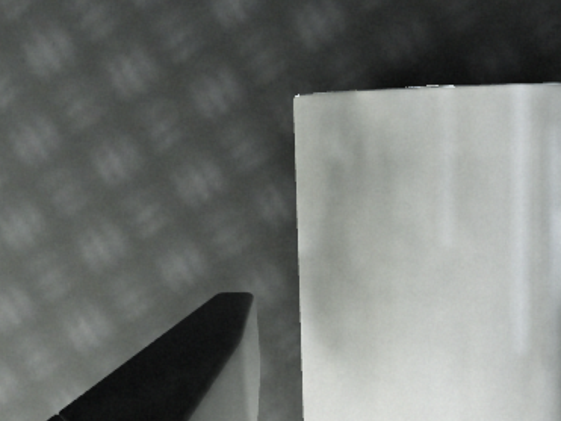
1. Quick check: fingertips to point 96,221, along the approach axis, how far?
2.9 cm
2. Point 130,224, left or right of the fingertips, and how much?
left: 4.1 cm
3. Left or right of the gripper: point 96,221?
left
4. tcp to point 130,224 along the approach axis, how far
2.9 cm
5. How far does point 124,297 sit from the gripper fingertips?
5.0 cm
